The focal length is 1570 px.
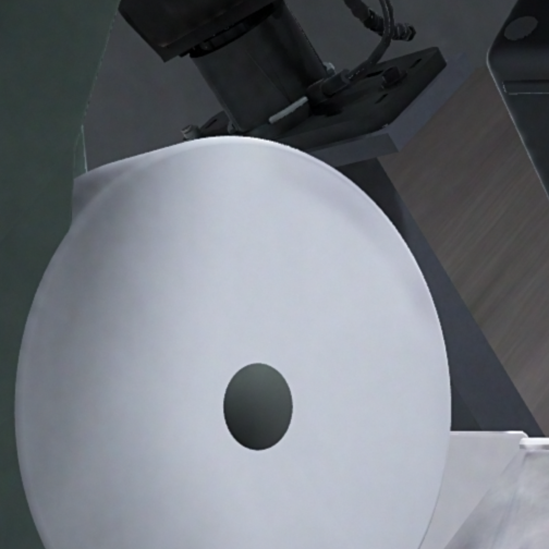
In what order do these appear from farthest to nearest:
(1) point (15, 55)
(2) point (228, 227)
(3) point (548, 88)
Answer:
(2) point (228, 227), (1) point (15, 55), (3) point (548, 88)

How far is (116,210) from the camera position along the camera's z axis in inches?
10.69

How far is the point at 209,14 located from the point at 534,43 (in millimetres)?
732

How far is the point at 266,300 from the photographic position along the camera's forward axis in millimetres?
290

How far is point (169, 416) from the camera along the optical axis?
275 millimetres

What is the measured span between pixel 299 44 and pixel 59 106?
62.5cm

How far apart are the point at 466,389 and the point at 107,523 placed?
27.68 inches

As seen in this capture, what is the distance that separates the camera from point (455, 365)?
0.949m

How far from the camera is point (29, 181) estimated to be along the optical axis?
0.262m

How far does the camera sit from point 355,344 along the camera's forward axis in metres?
0.303

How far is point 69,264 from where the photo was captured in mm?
265

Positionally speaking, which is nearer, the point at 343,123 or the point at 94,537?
the point at 94,537

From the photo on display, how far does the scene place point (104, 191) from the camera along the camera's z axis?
271 millimetres

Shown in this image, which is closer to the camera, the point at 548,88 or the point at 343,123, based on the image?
the point at 548,88

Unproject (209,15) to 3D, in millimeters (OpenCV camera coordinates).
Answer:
(-35, -139, 853)

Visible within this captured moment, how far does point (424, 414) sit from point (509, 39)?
18.5 cm

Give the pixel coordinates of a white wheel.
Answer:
(165,544)

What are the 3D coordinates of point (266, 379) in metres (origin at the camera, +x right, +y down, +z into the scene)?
(-0.002, 0.021, 0.321)
